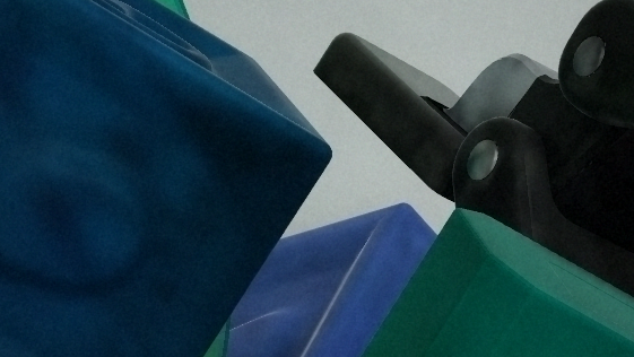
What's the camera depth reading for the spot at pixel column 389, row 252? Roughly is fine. 71 centimeters.
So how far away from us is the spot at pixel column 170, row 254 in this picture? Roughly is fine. 60 centimeters.
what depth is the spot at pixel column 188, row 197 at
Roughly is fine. 60 centimeters.
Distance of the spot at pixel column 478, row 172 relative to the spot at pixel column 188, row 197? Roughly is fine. 8 centimeters.
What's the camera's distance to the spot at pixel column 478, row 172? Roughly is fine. 53 centimeters.
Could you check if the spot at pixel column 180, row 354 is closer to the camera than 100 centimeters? Yes.
